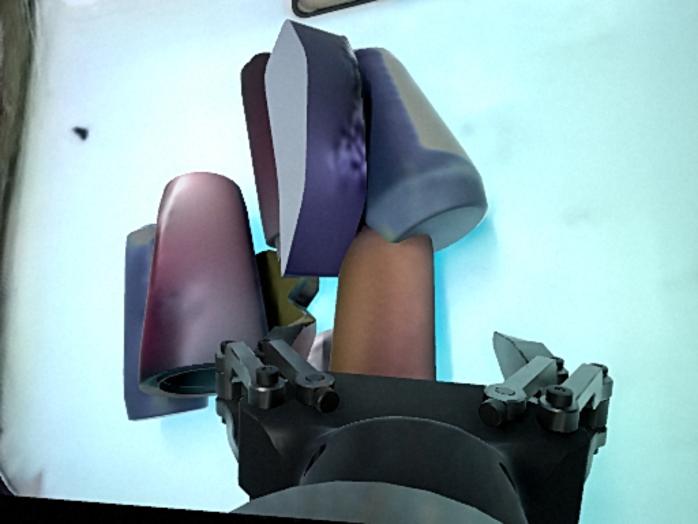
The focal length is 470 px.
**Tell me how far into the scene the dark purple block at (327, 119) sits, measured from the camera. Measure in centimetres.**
~20.1 cm

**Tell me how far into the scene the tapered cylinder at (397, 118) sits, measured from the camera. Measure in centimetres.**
~21.5 cm

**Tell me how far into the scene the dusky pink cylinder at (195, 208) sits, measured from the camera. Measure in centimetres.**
~23.3 cm

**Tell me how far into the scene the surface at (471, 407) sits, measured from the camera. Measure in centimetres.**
~13.2 cm

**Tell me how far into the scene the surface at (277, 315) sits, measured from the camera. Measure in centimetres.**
~25.0 cm

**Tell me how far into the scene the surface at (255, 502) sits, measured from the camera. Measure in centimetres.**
~5.6 cm

